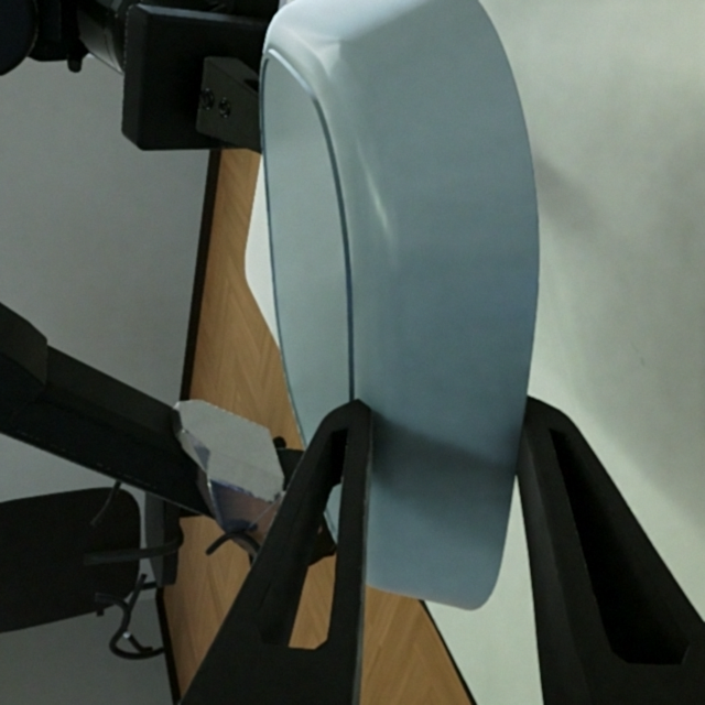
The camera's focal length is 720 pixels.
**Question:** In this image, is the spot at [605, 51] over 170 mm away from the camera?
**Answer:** Yes.

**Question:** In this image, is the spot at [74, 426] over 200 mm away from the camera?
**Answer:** Yes.

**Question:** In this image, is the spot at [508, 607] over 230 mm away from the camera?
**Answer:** Yes.

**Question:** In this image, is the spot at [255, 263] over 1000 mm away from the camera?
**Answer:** No.

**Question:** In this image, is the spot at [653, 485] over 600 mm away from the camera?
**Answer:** No.

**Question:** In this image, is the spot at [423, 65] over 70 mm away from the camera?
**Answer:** Yes.

